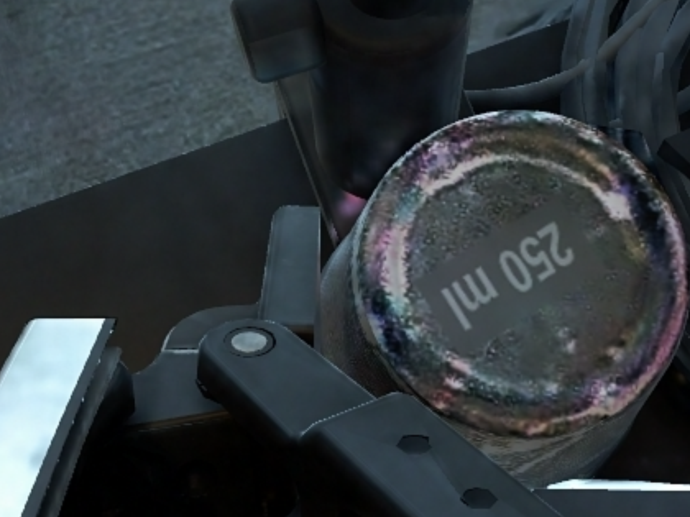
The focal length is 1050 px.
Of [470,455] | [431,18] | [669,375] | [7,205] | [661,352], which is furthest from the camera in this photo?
[7,205]

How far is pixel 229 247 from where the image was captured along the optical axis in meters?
0.257

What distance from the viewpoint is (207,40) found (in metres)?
1.159

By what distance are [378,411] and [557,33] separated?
0.201m

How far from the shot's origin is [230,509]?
120 mm

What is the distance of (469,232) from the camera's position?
17.2 cm

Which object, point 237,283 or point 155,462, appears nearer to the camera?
point 155,462

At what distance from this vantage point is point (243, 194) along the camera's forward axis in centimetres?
26.2

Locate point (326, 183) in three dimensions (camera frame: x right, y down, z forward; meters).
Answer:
(-0.005, -0.018, 0.253)

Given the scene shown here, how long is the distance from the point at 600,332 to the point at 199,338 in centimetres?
7.1

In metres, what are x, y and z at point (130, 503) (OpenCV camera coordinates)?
(-0.024, 0.027, 0.116)

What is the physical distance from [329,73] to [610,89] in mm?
90

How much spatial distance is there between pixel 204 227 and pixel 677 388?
0.389ft

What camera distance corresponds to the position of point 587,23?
0.869 feet

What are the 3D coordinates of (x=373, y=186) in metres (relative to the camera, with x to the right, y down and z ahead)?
(0.007, -0.017, 0.243)

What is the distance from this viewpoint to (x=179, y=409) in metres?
0.115

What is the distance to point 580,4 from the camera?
268 mm

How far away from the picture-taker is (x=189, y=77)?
1141mm

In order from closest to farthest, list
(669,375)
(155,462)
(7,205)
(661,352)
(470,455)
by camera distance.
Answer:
(470,455)
(155,462)
(661,352)
(669,375)
(7,205)

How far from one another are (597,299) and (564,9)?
1049 millimetres

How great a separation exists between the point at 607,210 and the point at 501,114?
24mm

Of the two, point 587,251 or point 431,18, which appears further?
point 431,18

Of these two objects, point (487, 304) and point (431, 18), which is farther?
point (431, 18)
